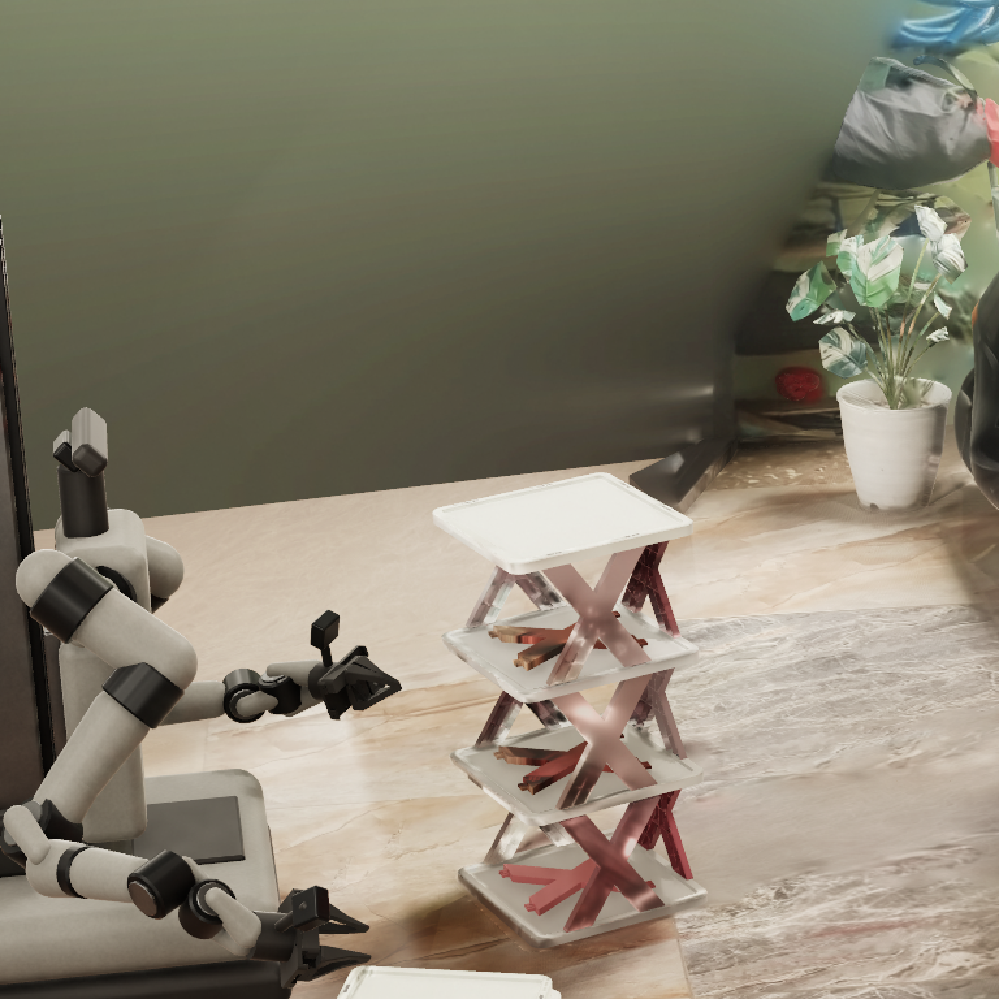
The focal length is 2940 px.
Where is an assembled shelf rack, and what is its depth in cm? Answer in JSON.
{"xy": [599, 526], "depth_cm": 397.6}
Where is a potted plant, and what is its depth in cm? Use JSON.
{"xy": [887, 470], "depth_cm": 560.8}
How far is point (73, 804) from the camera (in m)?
3.643
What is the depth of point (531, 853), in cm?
428.2
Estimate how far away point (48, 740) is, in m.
3.872
